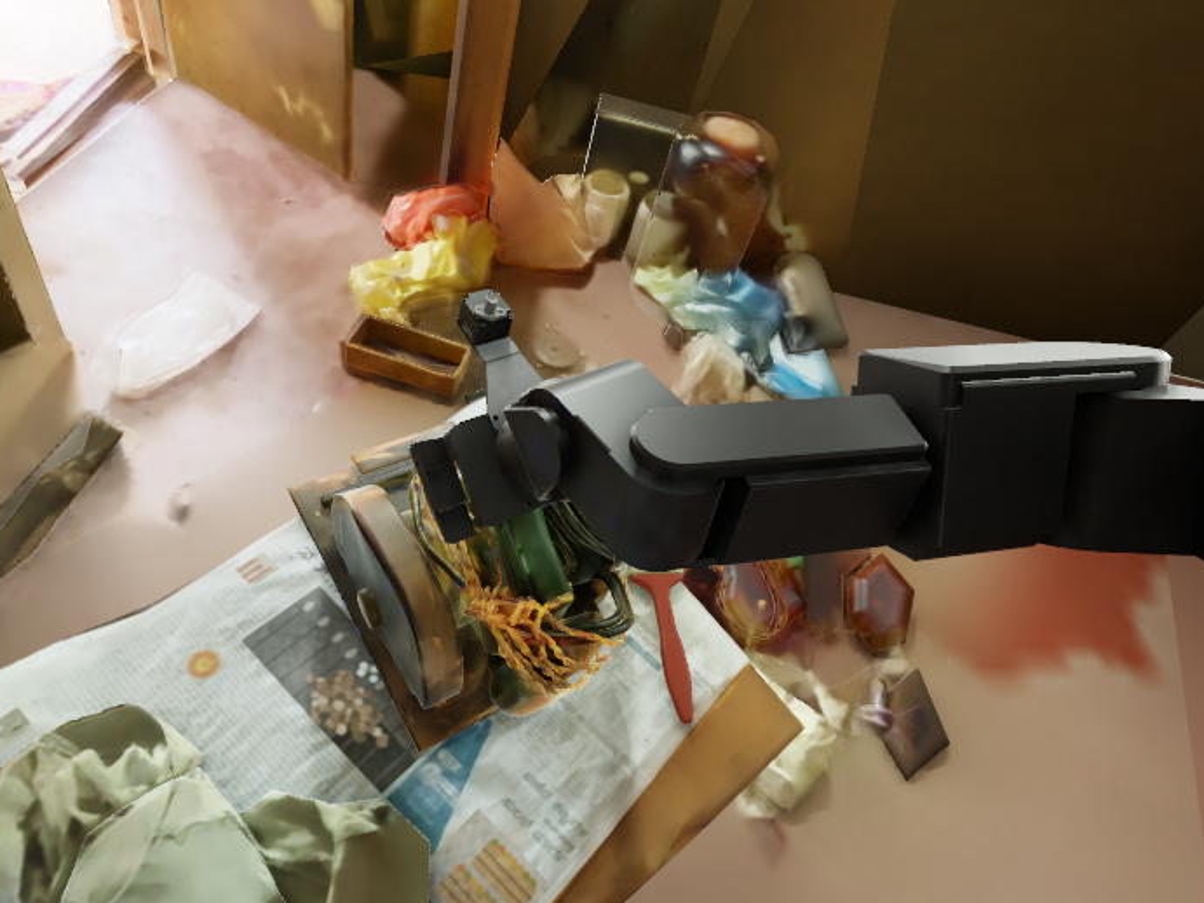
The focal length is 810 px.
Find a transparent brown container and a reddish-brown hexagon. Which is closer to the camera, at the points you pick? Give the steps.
Transparent brown container: at (746, 162), depth ≈ 188.8 cm
Reddish-brown hexagon: at (884, 591), depth ≈ 170.6 cm
Compare the depths: 170.6 < 188.8
Closer: reddish-brown hexagon
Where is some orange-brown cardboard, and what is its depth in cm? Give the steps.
Location: (520, 208)
Opposite edges: (490, 203), (581, 203)
Size in pixels = 581 - 490 = 91 px
True size ≈ 24.7 cm
Depth = focal length × true size / size in pixels = 810 × 24.7 / 91 = 219.9 cm
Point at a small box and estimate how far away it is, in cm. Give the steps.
Location: (401, 342)
Opposite edges: (350, 338), (464, 373)
Size in pixels = √((464 - 350)² + (373 - 338)²) = 119 px
True size ≈ 26.9 cm
Depth = focal length × true size / size in pixels = 810 × 26.9 / 119 = 183.1 cm
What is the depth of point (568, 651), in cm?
60.0
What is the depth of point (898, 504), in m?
0.42
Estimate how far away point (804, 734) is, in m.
1.45
